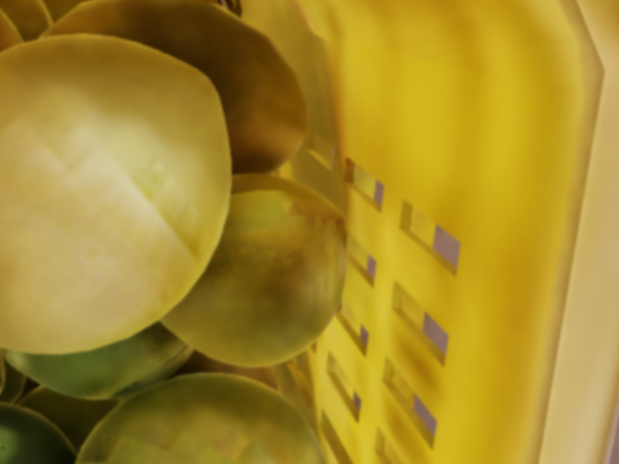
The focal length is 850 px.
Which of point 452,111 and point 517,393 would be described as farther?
point 452,111

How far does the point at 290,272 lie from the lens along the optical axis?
0.17 meters

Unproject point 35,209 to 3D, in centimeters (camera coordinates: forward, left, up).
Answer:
(12.9, 4.1, 0.3)

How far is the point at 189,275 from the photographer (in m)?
0.15

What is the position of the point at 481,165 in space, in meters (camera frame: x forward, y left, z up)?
(0.131, -0.026, 0.010)

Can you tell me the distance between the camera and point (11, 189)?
0.13 meters

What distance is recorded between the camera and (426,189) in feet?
0.50

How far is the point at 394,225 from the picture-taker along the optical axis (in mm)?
169

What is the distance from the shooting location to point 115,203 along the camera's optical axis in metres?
0.13

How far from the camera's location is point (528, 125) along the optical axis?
0.383ft

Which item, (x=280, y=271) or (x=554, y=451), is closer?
(x=554, y=451)

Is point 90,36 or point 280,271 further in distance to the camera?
point 280,271

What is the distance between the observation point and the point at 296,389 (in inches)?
9.66

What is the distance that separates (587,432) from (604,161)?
0.04 metres

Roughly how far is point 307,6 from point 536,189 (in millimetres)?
130

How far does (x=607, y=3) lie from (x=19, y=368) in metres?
0.15
